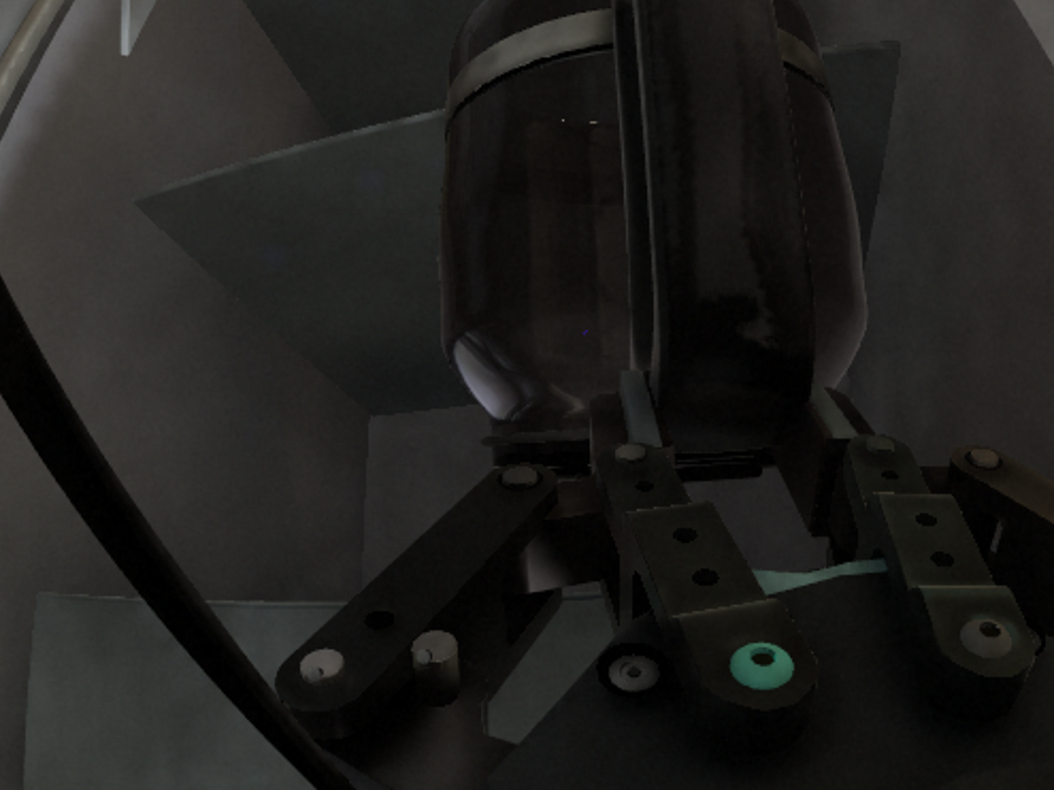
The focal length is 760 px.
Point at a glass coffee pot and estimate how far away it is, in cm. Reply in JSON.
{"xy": [688, 79], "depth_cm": 14.0}
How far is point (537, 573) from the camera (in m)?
0.118
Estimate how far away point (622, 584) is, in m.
0.108
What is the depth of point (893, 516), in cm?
9.6
